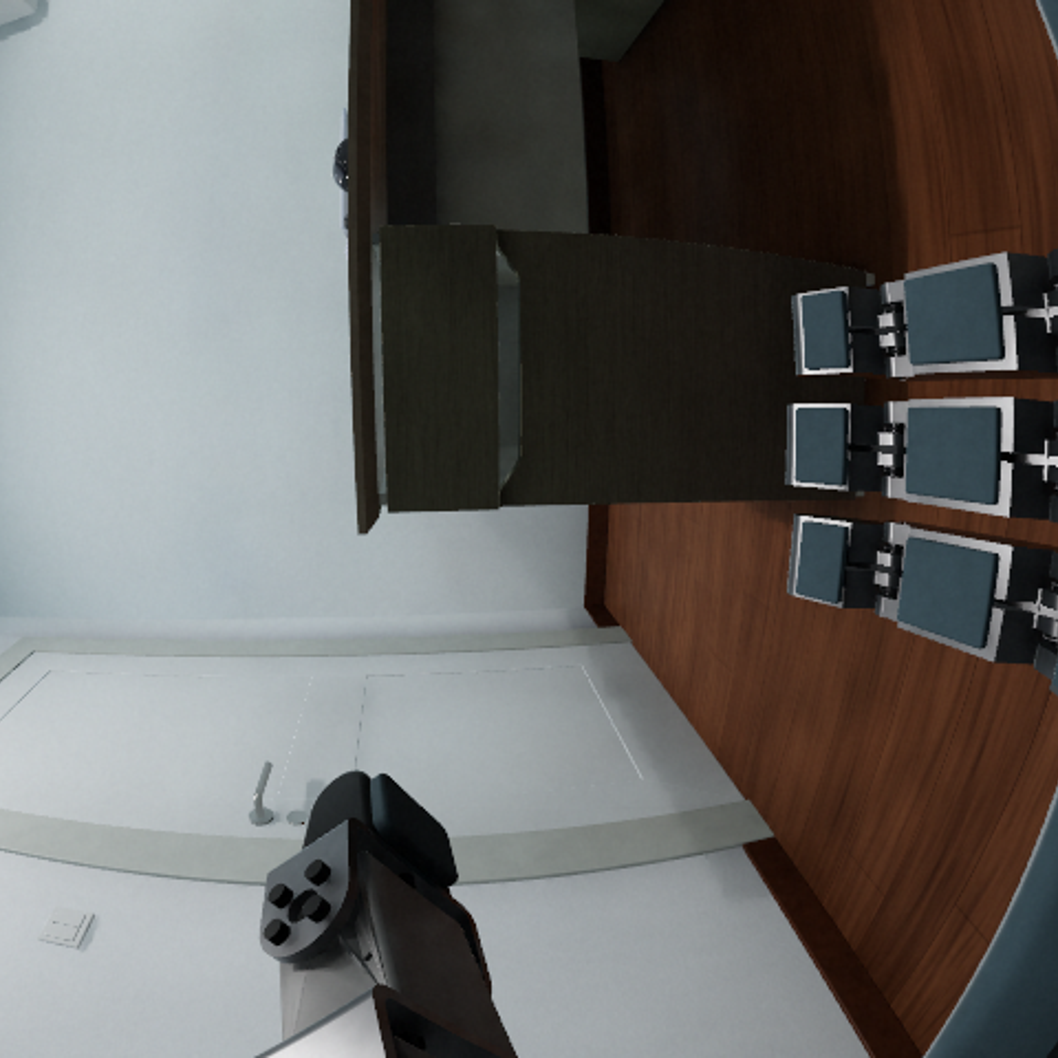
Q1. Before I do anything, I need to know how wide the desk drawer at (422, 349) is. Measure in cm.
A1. 13.1cm

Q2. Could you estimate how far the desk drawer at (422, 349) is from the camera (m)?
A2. 0.689m

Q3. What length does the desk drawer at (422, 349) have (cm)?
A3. 33.1cm

